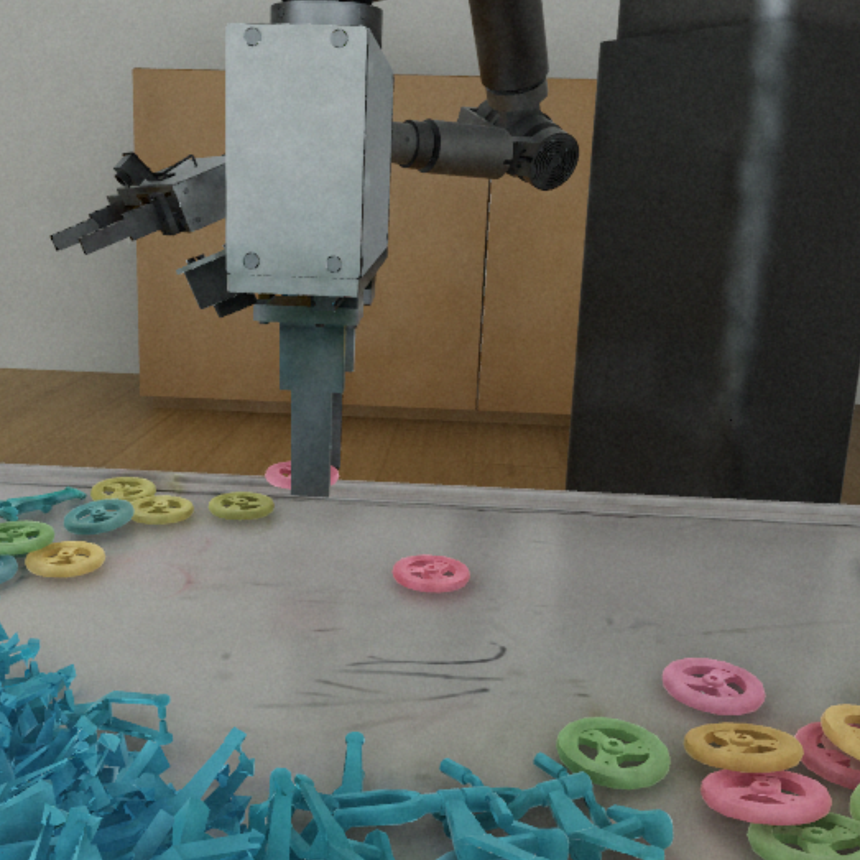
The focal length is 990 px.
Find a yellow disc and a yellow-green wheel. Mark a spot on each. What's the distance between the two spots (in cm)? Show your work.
Yellow disc: at (735, 742), depth ≈ 27.0 cm
Yellow-green wheel: at (252, 502), depth ≈ 46.4 cm
Difference across the image ≈ 15.9 cm
Depth difference = 46.4 - 27.0 = 19.4 cm
Total distance = sqrt(difference across the image^2 + depth difference^2) = sqrt(15.9^2 + 19.4^2) = 25.1 cm
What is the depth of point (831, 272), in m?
0.699
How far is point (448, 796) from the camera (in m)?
0.241
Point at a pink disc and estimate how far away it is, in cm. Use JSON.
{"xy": [722, 702], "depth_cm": 29.7}
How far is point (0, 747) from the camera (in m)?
0.221
